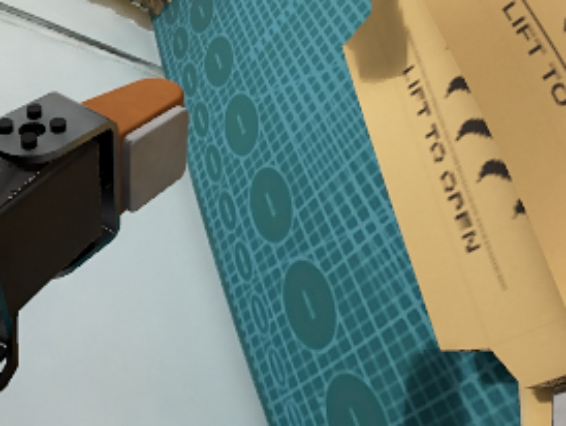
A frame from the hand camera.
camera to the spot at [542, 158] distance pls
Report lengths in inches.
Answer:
Around 7.4 in.
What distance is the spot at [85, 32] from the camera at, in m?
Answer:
Estimated at 0.523 m.
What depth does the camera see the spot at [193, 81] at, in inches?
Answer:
About 20.0 in.
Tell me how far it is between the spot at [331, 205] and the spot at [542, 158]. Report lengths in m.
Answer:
Approximately 0.178 m.
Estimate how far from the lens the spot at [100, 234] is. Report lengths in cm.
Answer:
14.4 cm.
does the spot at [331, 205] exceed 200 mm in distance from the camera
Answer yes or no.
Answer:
yes
